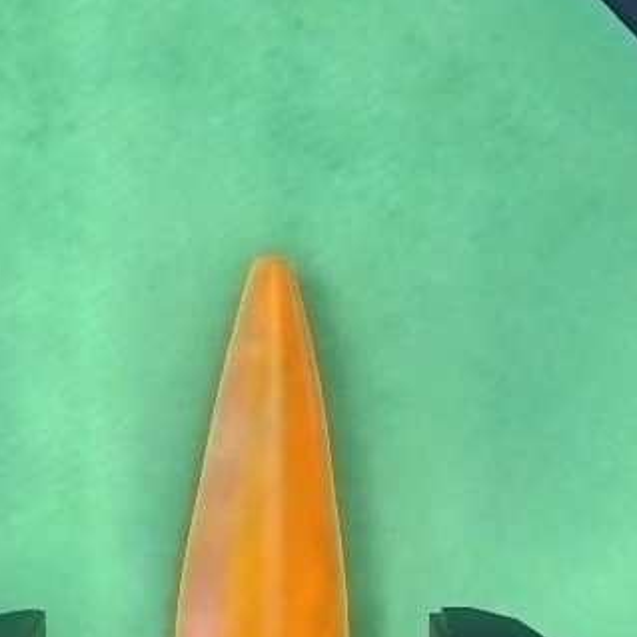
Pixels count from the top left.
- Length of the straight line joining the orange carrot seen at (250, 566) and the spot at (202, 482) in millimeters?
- approximately 17 millimetres
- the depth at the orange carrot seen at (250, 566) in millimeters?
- approximately 145 millimetres
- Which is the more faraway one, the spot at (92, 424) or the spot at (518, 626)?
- the spot at (92, 424)
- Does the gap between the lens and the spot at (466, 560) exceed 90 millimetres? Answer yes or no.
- yes
